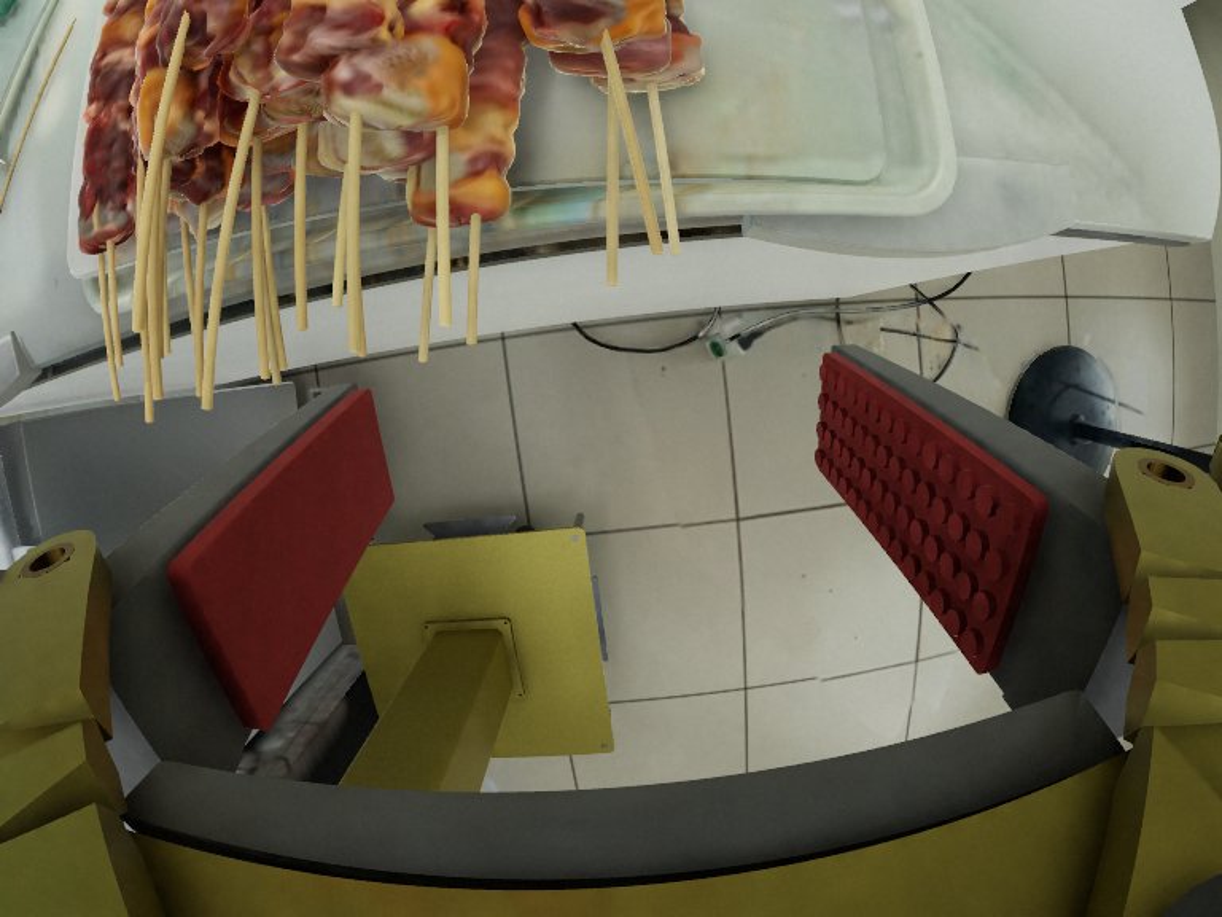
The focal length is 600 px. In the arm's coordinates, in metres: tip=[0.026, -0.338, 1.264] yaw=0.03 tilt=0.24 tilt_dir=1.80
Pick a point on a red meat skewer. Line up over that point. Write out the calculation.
Red meat skewer: pixel (253, 83)
Going straight down, the gripper lands at: (621, 356)
Error right in the image ≈ -0.125 m
Error up in the image ≈ 0.132 m
Image right, in the arm's axes = (cos(yaw), sin(yaw)) = (cos(0.03), sin(0.03)) = (1.000, 0.030)
Image up, in the arm's axes = (-sin(yaw), cos(yaw)) = (-0.030, 1.000)
Move = error right × image right + error up × image up = -0.125 × (1.000, 0.030) + 0.132 × (-0.030, 1.000) = (-0.129, 0.128) m
Goal = tip + move = (0.026, -0.338) + (-0.129, 0.128) = (-0.103, -0.210) m
Distance to move = √((-0.129)² + 0.128²) = 0.182 m
Lined up before the move (within 0.02 m)? 0.182 ≥ 0.02, so no
